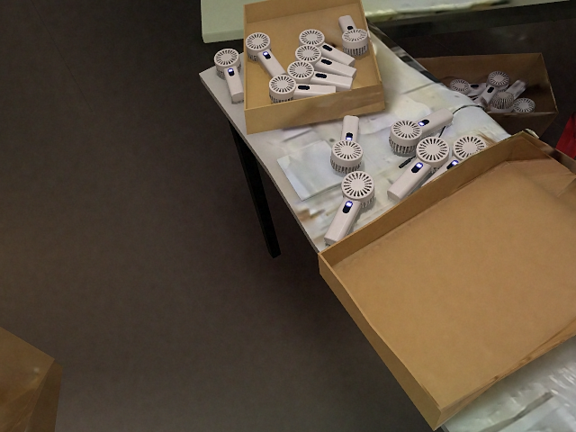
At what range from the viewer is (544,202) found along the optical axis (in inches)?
34.03

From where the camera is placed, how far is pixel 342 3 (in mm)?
1268

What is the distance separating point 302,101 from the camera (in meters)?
1.011

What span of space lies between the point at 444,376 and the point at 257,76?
77.2cm

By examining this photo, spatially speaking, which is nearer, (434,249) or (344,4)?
(434,249)

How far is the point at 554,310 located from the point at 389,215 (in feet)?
0.946

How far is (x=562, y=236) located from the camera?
0.822 meters

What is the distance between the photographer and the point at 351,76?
3.540ft

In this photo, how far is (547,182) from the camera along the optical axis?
0.867 metres

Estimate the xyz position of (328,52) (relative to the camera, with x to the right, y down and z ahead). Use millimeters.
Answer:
(91, -372, 1120)

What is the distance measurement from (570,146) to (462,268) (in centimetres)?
90.2

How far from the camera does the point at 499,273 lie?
79.9 cm

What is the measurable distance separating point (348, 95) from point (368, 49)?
21.6 centimetres

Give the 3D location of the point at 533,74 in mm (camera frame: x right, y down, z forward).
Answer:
(702, -406, 1407)

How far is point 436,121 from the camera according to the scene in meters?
0.970

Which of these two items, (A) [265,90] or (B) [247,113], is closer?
(B) [247,113]

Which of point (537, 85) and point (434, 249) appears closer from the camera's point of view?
point (434, 249)
